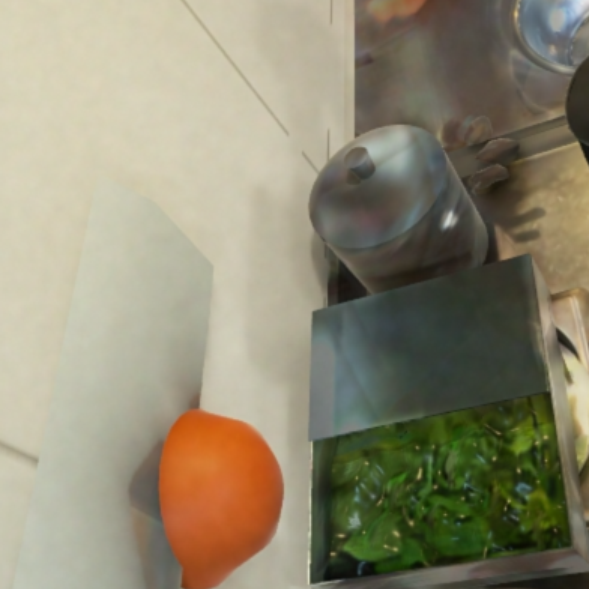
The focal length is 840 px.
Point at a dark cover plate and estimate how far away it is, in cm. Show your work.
Position in the image: (400, 341)
Opposite edges: (309, 370), (539, 322)
Size in pixels = sqrt((539 - 309)^2 + (370 - 322)^2) = 235 px
Physical size: about 24.6 cm
Distance from the camera = focal length * physical size / size in pixels = 840 * 24.6 / 235 = 87.9 cm
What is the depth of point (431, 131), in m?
1.251
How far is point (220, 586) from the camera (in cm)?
71.8
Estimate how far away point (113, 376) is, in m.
0.625
